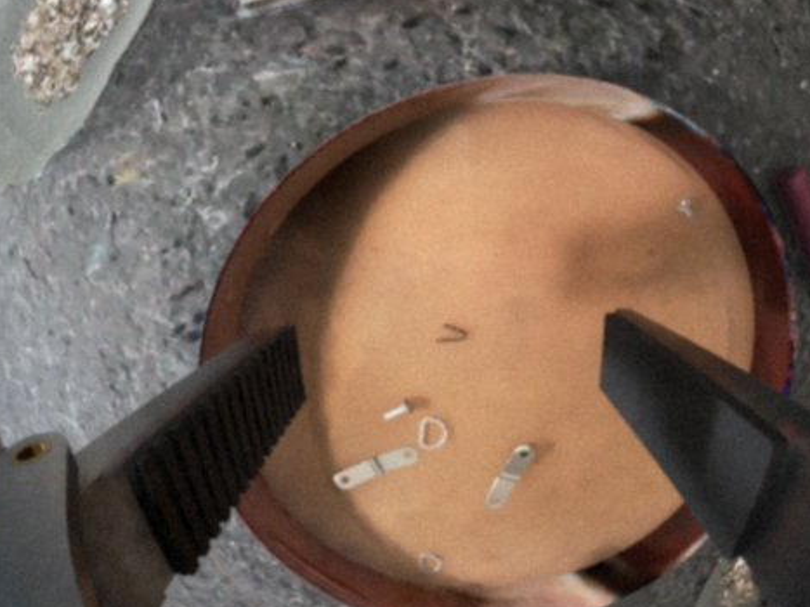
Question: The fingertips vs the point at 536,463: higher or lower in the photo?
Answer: Higher

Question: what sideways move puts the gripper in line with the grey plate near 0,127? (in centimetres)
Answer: Left 24 centimetres

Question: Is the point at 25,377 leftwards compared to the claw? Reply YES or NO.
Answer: YES

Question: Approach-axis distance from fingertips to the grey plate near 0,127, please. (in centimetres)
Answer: 3 centimetres

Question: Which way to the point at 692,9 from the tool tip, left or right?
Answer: Right

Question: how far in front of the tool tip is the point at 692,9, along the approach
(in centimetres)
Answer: 4 centimetres

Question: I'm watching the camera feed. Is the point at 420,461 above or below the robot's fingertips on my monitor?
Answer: Below

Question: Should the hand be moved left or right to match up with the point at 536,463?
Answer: Right

